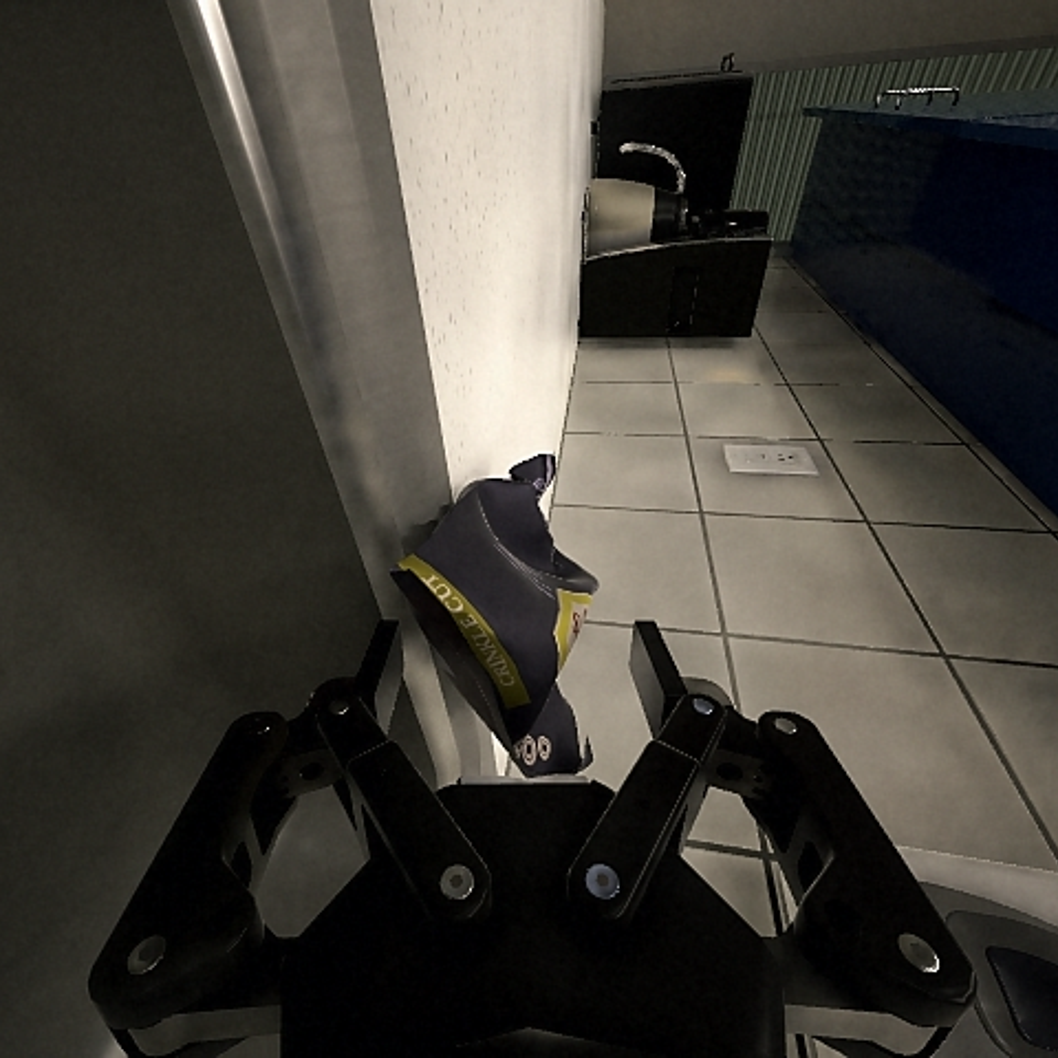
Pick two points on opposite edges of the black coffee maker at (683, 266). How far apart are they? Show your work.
True size: about 35.6 cm
Endpoints: (580, 262), (764, 270)
Size in pixels = sqrt((764 - 580)^2 + (270 - 262)^2) = 184 px
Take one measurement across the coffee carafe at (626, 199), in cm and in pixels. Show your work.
True size: about 20.1 cm
Endpoints: (588, 199), (687, 199)
Size in pixels = 687 - 588 = 99 px
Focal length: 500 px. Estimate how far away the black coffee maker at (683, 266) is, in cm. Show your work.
Distance = focal length * true size / size in pixels = 500 * 35.6 / 184 = 96.7 cm
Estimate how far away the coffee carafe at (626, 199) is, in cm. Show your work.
Distance = focal length * true size / size in pixels = 500 * 20.1 / 99 = 101.5 cm
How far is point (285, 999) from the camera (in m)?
0.079
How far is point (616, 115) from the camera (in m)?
1.056
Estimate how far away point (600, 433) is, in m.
0.842
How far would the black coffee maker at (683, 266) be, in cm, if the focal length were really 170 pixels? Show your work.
Distance = focal length * true size / size in pixels = 170 * 35.6 / 184 = 32.9 cm
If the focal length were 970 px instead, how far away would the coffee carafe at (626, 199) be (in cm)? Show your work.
Distance = focal length * true size / size in pixels = 970 * 20.1 / 99 = 196.9 cm
